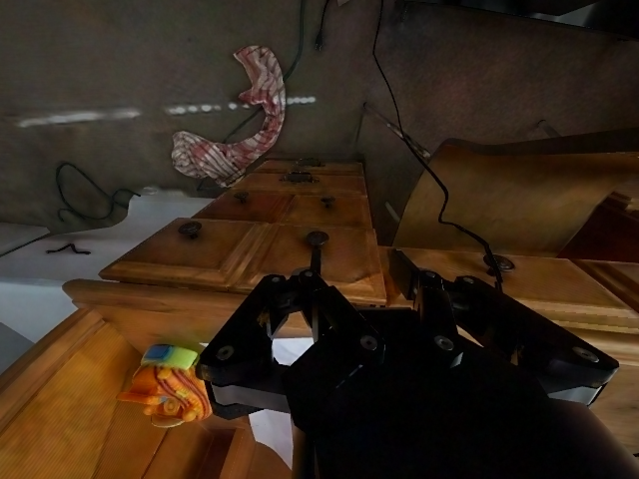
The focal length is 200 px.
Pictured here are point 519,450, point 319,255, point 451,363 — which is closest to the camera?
point 519,450

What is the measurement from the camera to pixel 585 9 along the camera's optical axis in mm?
435

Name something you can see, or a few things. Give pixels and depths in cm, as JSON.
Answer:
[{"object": "orange toy car", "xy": [178, 392], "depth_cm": 22.5}, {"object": "black cord", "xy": [498, 283], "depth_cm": 19.8}, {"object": "red striped cloth", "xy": [202, 153], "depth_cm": 79.7}]

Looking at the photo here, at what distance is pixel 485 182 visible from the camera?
43.2 centimetres

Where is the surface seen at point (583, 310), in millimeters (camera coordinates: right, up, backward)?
(270, -73, -206)

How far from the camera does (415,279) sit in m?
0.12

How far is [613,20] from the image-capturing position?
439 mm

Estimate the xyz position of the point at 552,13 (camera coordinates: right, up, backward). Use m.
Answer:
(0.506, 0.490, -0.438)

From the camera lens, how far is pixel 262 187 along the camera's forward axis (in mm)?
500

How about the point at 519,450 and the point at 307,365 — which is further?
the point at 307,365

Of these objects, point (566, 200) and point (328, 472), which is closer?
point (328, 472)

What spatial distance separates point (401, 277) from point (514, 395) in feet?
0.35

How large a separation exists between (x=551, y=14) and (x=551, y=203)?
41.6 centimetres

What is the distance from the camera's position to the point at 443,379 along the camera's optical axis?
0.208 feet

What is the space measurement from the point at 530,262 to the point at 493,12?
1.936 ft

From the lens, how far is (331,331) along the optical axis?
83 millimetres

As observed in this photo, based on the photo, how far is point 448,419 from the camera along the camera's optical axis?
0.04 m
